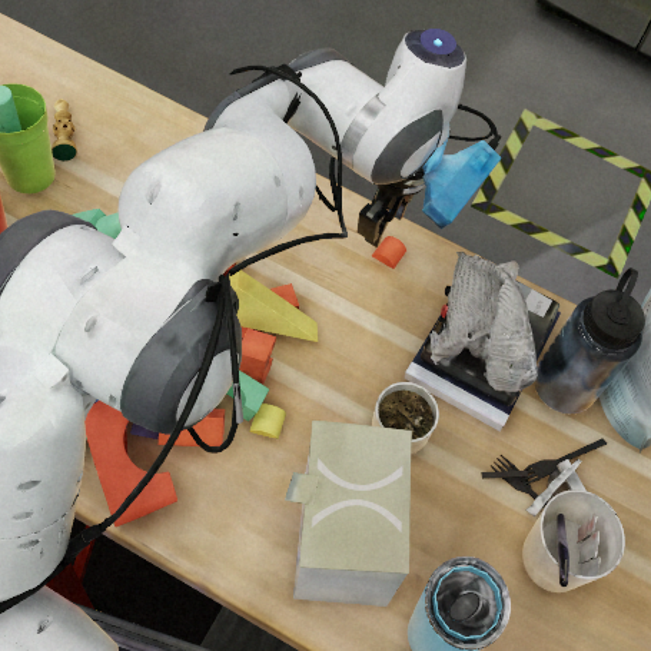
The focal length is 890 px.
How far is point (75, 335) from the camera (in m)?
0.637
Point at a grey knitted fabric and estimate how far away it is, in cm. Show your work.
Position in the image: (481, 325)
Endpoints: (442, 308), (533, 338)
Size in pixels = sqrt((533 - 442)**2 + (338 - 308)**2) = 96 px
Actual size ~ 12.4 cm
Distance from the camera = focal length * actual size / size in pixels = 890 * 12.4 / 96 = 115.0 cm
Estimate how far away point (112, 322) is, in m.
0.633
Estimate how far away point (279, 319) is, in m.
1.173
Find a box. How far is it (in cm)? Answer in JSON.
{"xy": [364, 561], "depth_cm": 91.5}
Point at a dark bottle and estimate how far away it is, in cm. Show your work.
Position in the image: (565, 382)
Endpoints: (554, 339), (612, 381)
Size in pixels = sqrt((612 - 554)**2 + (381 - 339)**2) = 72 px
Actual size ~ 9.0 cm
Distance from the camera = focal length * actual size / size in pixels = 890 * 9.0 / 72 = 111.2 cm
